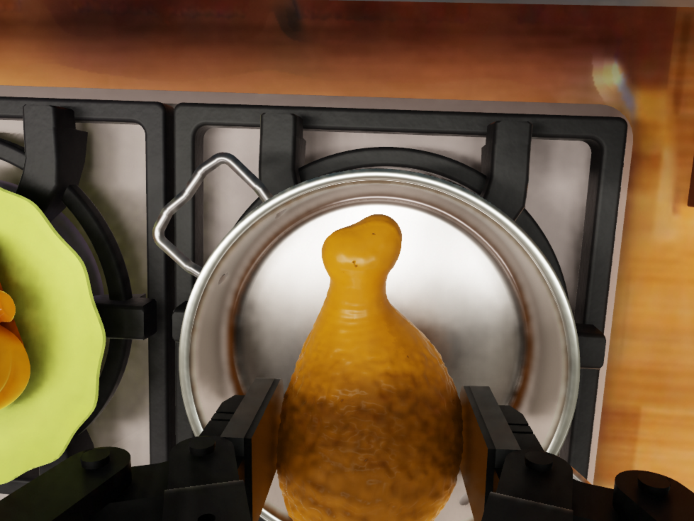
estimated 3D distance, the orange brown chicken drumstick near (x=399, y=431) to the point at (x=256, y=258) = 8 cm
dist the point at (x=567, y=212) to the point at (x=32, y=514) = 17 cm
farther item, the orange brown chicken drumstick near (x=399, y=431) vs the point at (x=407, y=265) = The point at (x=407, y=265)
closer one (the point at (x=32, y=514), the point at (x=256, y=258)) = The point at (x=32, y=514)
the point at (x=436, y=324) observed depth = 18 cm
